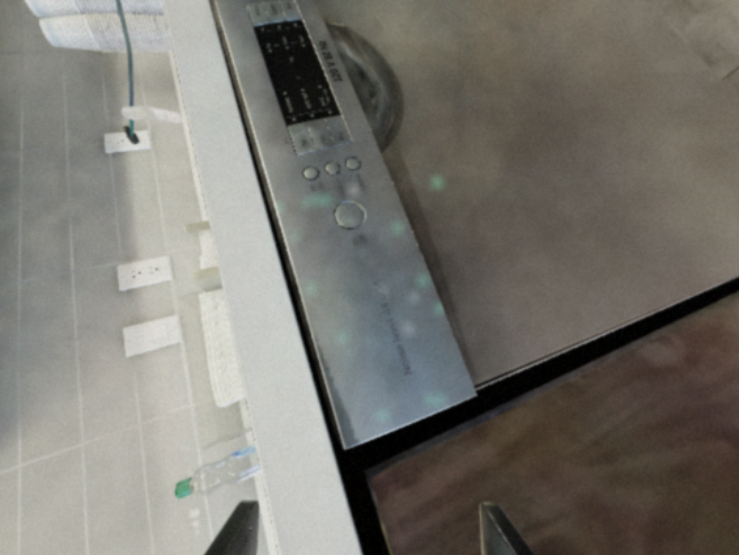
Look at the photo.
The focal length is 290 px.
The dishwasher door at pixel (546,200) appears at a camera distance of 282 mm.
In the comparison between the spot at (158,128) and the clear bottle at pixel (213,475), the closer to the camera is the clear bottle at pixel (213,475).
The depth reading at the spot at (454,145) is 279 mm.
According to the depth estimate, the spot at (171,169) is 863 mm from the camera.
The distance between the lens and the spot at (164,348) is 692 mm.
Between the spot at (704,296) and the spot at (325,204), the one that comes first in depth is the spot at (325,204).
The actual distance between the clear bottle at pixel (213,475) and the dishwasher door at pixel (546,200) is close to 692 mm.
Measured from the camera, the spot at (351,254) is 206 mm away.
